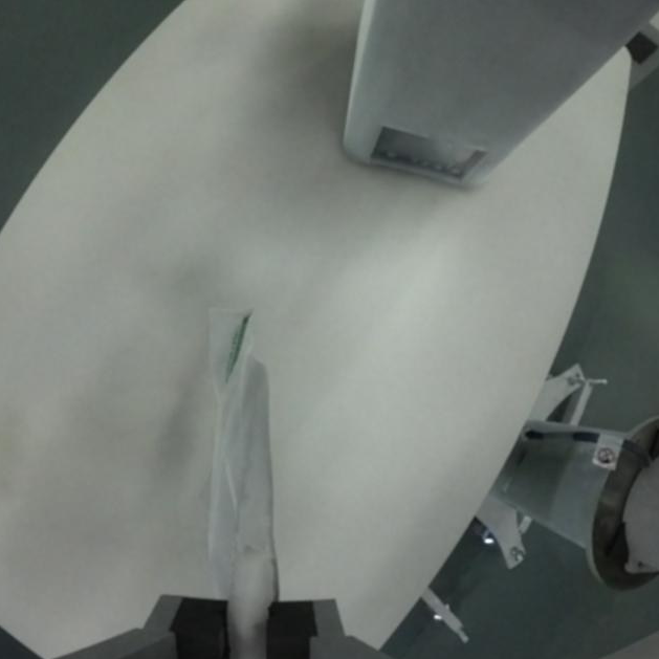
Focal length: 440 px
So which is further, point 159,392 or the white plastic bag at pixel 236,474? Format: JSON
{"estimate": "point 159,392"}

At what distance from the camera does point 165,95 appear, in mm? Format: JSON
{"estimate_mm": 413}

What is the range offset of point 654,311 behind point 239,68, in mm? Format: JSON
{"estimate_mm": 887}

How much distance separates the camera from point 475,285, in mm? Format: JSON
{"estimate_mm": 431}

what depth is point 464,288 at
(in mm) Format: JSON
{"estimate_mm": 429}

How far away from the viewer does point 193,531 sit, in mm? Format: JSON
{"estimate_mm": 376}

